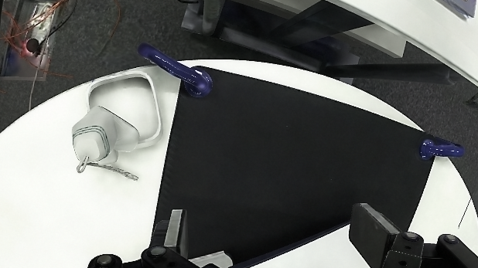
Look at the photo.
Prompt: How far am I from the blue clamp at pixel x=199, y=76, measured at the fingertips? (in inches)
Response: 8.0 in

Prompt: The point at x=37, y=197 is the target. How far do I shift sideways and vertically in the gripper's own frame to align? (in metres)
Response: Left: 0.265 m, then down: 0.078 m

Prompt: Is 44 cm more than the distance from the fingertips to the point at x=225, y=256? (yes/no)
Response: Yes

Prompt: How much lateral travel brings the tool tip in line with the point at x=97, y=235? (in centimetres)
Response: Left: 18.2 cm

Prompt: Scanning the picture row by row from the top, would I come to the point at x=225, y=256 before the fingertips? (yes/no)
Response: No

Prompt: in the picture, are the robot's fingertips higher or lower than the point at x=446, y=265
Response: Higher

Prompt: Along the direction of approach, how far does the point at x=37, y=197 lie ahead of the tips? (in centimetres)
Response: 21.0 cm

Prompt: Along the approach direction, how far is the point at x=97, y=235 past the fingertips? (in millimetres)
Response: 210 mm

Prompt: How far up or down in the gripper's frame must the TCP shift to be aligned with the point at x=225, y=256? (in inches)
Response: Down: 6.1 in

